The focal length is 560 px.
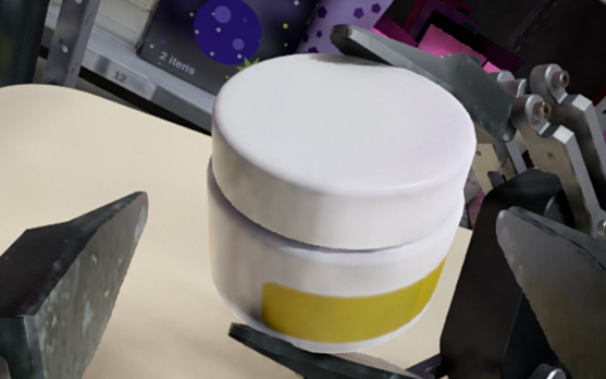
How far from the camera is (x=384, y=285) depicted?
118 millimetres

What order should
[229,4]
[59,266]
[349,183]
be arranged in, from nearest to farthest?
[59,266]
[349,183]
[229,4]

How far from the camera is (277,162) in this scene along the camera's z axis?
4.19 inches

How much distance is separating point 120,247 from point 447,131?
0.072m

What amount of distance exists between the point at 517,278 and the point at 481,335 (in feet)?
0.207

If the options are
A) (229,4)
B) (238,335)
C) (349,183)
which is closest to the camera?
(349,183)

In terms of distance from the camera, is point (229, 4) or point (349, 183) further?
point (229, 4)

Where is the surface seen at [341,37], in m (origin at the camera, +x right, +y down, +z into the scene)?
(0.009, -0.037, 0.139)

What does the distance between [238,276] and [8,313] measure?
0.195 ft

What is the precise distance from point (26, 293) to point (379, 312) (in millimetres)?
74

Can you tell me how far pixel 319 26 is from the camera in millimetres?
672

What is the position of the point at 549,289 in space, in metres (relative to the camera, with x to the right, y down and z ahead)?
(0.046, 0.019, 0.107)

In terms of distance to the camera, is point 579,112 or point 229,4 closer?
point 579,112

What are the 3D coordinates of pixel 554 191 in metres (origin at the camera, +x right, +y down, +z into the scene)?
(0.080, 0.001, 0.183)

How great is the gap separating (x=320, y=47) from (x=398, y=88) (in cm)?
56.0

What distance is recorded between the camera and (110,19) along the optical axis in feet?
2.312

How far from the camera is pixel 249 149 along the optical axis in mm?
109

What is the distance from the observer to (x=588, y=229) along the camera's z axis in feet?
0.594

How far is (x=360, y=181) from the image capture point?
4.10 inches

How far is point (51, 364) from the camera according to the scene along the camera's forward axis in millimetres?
77

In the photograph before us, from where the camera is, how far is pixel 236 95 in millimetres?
125

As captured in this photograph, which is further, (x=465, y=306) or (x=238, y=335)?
(x=465, y=306)

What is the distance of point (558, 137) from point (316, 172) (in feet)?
0.320
